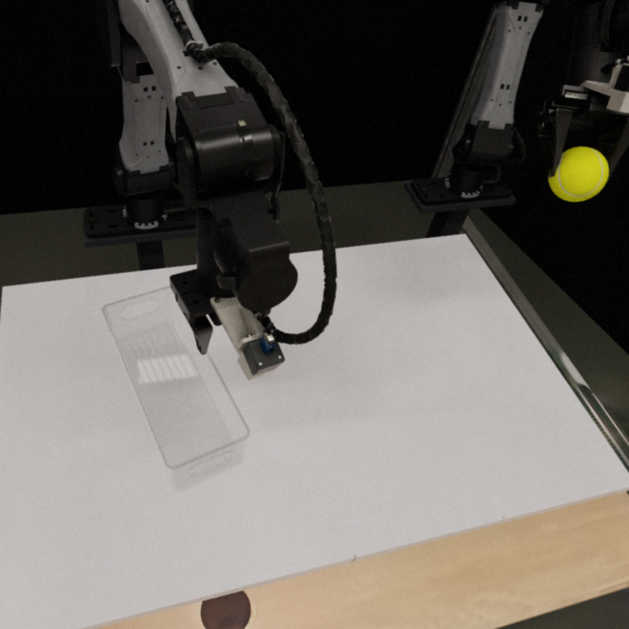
Is pixel (x=19, y=8) nearer the camera than the yellow tennis ball at (x=576, y=167), or is it the reverse? Use a full sentence.
Answer: Out of pixel (x=19, y=8) and the yellow tennis ball at (x=576, y=167), closest to the camera is the yellow tennis ball at (x=576, y=167).
how far is the clear plastic long tray at (x=206, y=435) from the yellow tennis ball at (x=576, y=167) in real life
Give it in cm. Use a full sentence.
Answer: The distance separating the yellow tennis ball at (x=576, y=167) and the clear plastic long tray at (x=206, y=435) is roughly 56.0 cm.
Measured from the camera, is pixel (x=263, y=589) farther than pixel (x=434, y=77)?
Answer: No.
For this image, determine the depth of pixel (x=231, y=226). Give it in cm. Use a full sentence.
Answer: Pixel (x=231, y=226) has a depth from the camera of 45.8 cm.
what depth is the clear plastic long tray at (x=206, y=435) at
Give it in cm. Use a full sentence.
Answer: The distance between the lens and the clear plastic long tray at (x=206, y=435) is 70.1 cm.
